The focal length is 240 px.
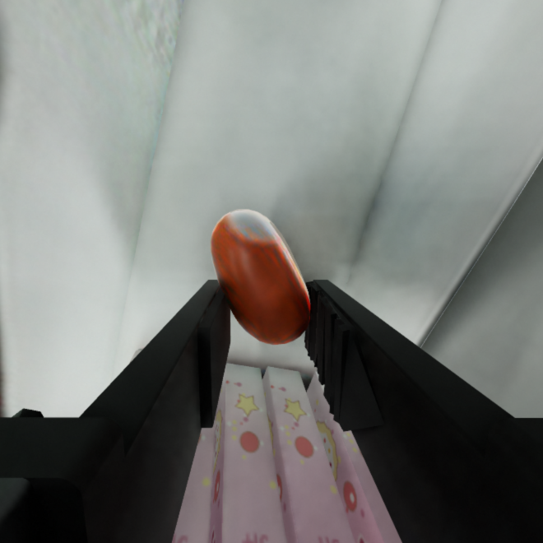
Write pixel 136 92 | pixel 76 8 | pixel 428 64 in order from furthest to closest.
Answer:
pixel 428 64
pixel 136 92
pixel 76 8

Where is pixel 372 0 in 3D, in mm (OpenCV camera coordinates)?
(39, -107, 92)

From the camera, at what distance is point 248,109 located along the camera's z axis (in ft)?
0.32

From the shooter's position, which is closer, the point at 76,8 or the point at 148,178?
the point at 76,8

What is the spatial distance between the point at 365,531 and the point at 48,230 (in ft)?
0.51

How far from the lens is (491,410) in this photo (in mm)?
35

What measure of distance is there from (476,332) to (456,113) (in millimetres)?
90

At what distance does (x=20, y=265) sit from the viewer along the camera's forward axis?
79mm

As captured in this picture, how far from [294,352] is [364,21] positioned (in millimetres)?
158

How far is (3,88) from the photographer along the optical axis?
0.181ft

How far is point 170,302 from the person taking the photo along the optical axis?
12.1 centimetres

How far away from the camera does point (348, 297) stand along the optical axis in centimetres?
8.2

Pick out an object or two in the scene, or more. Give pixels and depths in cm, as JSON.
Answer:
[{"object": "orange trinket", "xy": [252, 253], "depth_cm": 7.6}]

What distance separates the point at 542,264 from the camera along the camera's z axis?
99 millimetres

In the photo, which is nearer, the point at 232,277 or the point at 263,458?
the point at 232,277

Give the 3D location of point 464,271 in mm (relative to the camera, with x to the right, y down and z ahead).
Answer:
(73, -1, 99)

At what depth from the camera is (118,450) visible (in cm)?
2.5

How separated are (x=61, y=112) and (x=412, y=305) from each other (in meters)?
0.15
